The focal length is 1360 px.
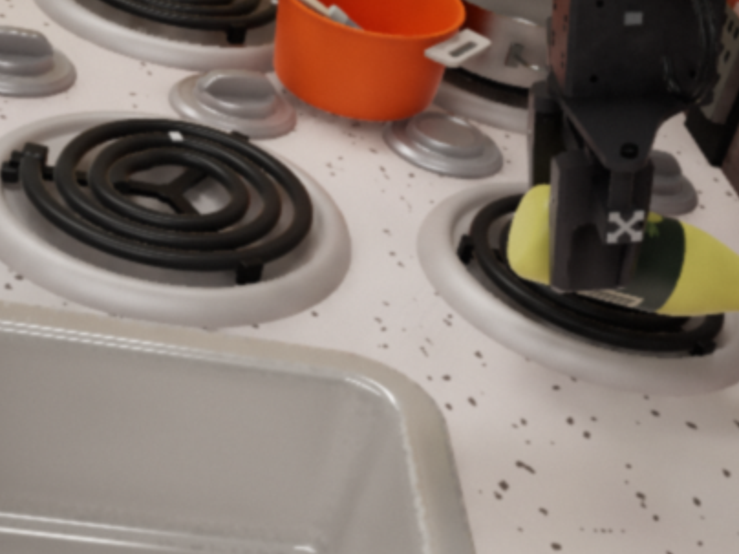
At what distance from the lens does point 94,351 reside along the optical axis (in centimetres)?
42.1

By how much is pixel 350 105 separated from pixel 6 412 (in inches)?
9.02

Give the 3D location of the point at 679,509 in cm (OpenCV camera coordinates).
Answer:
(9.7, 7.3, 42.4)

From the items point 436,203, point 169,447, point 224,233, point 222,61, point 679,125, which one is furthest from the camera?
point 679,125

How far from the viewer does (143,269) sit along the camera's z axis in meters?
0.46

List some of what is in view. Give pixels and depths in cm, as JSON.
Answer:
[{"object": "yellow bottle", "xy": [694, 280], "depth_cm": 44.9}, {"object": "silver round disc", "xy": [463, 145], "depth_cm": 59.6}]

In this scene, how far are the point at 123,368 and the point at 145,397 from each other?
0.01 m

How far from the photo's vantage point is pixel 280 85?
0.62m

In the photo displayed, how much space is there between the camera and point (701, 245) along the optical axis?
0.45m

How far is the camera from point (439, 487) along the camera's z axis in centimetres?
39.9

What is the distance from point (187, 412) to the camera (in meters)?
0.43

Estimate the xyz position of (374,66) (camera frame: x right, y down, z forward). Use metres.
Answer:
(0.002, -0.090, 0.580)

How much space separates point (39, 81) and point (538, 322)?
0.23 meters

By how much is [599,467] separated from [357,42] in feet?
0.74

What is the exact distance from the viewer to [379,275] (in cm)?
50.0

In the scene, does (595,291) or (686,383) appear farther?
(686,383)

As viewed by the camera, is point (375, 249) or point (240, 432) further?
point (375, 249)

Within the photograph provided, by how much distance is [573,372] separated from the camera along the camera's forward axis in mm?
473
